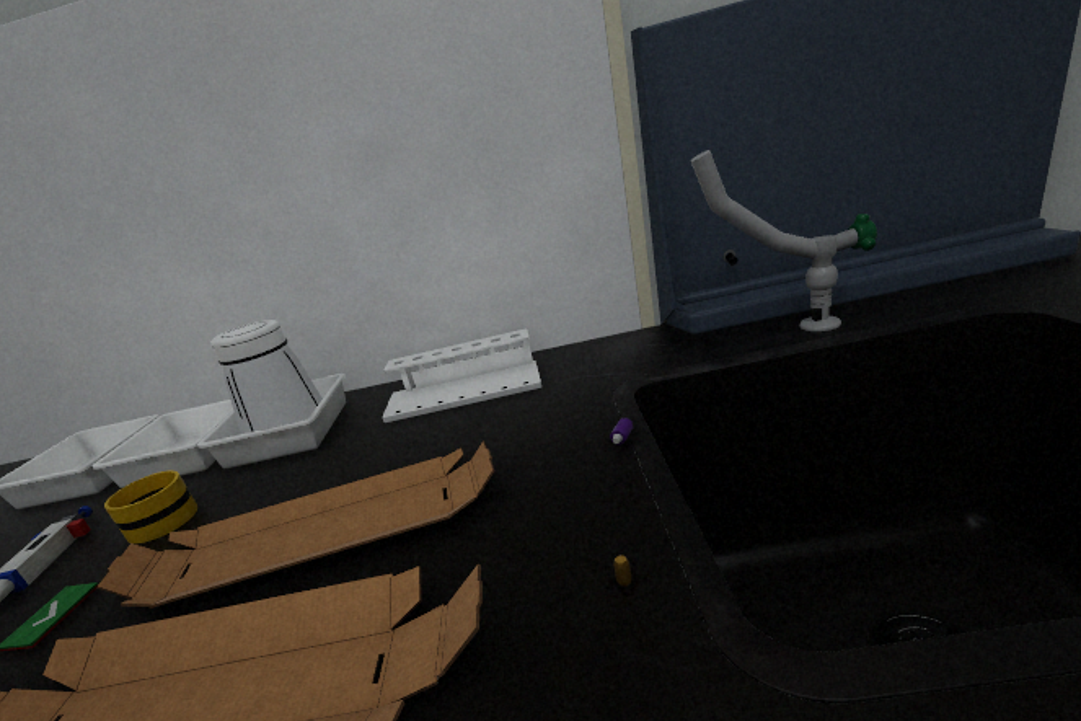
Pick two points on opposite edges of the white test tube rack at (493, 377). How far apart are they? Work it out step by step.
Physical span ≈ 21.3 cm
Opposite edges: (404, 387), (533, 358)
Span in pixels = √((533 - 404)² + (387 - 358)²) = 132 px
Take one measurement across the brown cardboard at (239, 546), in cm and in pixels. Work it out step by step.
Physical span ≈ 39.2 cm
Opposite edges: (97, 588), (492, 473)
Span in pixels = √((492 - 97)² + (588 - 473)²) = 411 px
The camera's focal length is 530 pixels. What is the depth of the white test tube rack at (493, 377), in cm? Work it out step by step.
Depth = focal length × physical span / span in pixels = 530 × 21.3 / 132 = 85.5 cm
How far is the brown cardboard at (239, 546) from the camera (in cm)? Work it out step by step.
Depth = focal length × physical span / span in pixels = 530 × 39.2 / 411 = 50.5 cm
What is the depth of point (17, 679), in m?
0.459
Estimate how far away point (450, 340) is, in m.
0.922
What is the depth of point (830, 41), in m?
0.721
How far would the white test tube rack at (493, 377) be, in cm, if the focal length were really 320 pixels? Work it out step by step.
Depth = focal length × physical span / span in pixels = 320 × 21.3 / 132 = 51.6 cm
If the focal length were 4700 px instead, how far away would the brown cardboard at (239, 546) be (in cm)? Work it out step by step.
Depth = focal length × physical span / span in pixels = 4700 × 39.2 / 411 = 448.3 cm
